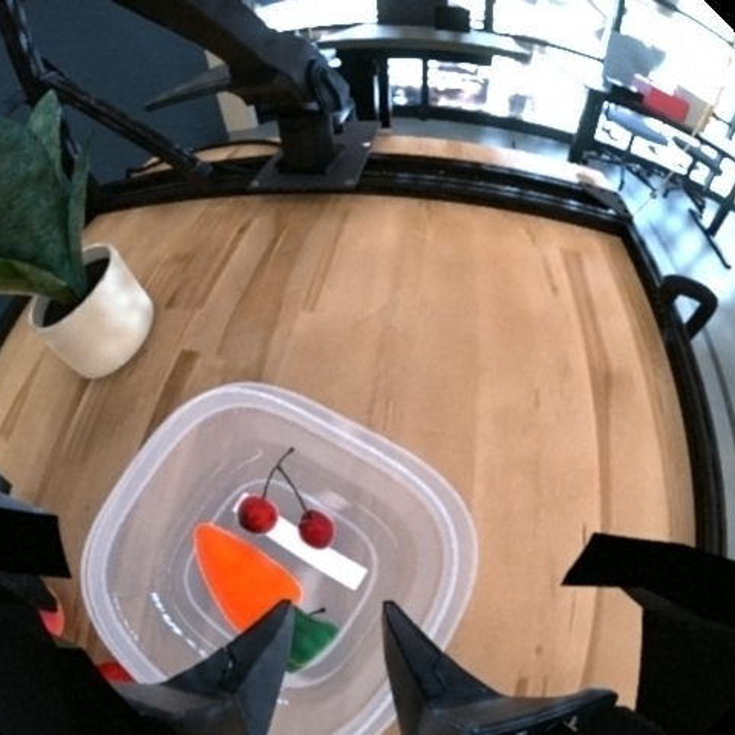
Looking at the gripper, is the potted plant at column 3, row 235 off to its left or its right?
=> Left.
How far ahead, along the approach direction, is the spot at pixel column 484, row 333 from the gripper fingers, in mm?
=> 148 millimeters.
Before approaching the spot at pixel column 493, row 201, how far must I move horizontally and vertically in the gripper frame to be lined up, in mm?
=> 153 millimeters right / 252 millimeters up.
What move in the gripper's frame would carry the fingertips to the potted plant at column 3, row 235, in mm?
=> 206 millimeters left / 161 millimeters up / 30 millimeters forward.
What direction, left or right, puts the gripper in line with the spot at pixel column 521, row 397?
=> Right.
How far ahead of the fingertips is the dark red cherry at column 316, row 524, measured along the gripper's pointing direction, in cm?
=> 6.4 centimeters.
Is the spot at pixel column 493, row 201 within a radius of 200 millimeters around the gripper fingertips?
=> No.
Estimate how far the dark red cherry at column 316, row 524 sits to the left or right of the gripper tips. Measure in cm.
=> 1.3 centimeters left.
